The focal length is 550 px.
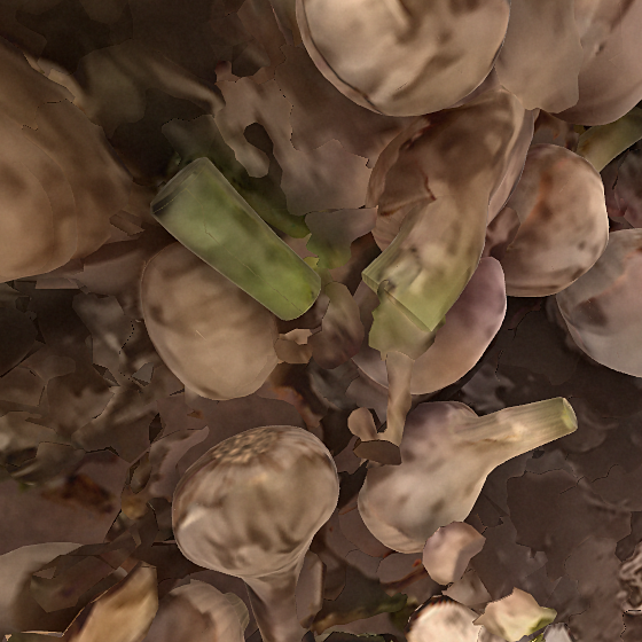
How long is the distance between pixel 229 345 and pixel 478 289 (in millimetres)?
71

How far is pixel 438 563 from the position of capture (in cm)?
15.7

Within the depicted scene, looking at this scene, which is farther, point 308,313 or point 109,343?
point 109,343

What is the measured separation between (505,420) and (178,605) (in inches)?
4.45

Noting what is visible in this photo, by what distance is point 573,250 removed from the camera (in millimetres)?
165

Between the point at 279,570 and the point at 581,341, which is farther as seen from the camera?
the point at 581,341

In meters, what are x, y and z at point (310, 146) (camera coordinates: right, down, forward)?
(-0.003, -0.044, 0.136)

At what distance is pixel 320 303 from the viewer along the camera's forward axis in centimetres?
15.7

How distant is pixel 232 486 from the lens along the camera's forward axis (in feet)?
0.490

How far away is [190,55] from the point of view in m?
0.125

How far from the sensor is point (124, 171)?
4.47 inches

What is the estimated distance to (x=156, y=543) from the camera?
0.585ft

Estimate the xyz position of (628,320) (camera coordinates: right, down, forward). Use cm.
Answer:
(9.6, 0.0, 17.2)

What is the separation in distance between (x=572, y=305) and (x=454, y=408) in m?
0.054

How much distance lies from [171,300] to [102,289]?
3.0cm

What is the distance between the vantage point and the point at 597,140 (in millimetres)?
195

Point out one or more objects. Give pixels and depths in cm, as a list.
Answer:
- trimmed garlic bulb (449, 455): 17.0 cm

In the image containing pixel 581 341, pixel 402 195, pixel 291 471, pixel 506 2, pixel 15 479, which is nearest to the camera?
pixel 506 2
